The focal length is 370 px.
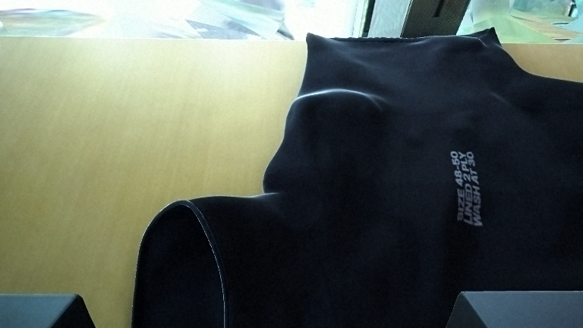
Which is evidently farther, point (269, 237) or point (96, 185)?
point (96, 185)

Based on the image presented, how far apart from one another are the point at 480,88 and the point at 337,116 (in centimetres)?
14.3

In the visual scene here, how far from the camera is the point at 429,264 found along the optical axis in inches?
8.85

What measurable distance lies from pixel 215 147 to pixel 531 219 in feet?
0.77

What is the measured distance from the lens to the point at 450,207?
0.24m

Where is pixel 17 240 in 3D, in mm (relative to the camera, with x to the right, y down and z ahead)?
(-192, 53, 261)

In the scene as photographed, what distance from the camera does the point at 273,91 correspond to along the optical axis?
34.1 centimetres

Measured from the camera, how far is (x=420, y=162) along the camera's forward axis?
0.26 m

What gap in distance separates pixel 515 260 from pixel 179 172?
0.24m

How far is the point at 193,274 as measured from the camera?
23.5 cm

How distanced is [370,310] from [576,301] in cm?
17.6

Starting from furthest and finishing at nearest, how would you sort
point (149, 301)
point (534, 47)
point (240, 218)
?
point (534, 47) → point (149, 301) → point (240, 218)

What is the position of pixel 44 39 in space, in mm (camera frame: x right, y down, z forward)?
(-251, -127, 378)

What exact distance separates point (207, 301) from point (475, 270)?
16.8 cm

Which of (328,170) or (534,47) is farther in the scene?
(534,47)

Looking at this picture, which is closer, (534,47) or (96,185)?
(96,185)

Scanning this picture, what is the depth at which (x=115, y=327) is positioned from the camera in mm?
230

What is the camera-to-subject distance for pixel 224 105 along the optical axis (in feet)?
1.09

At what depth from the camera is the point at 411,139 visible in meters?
0.27

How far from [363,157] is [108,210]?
18.8 cm

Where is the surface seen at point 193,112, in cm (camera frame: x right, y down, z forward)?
(-8.5, -4.5, 32.6)

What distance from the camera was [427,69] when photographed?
1.096ft

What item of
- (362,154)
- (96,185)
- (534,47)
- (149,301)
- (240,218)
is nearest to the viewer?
(240,218)
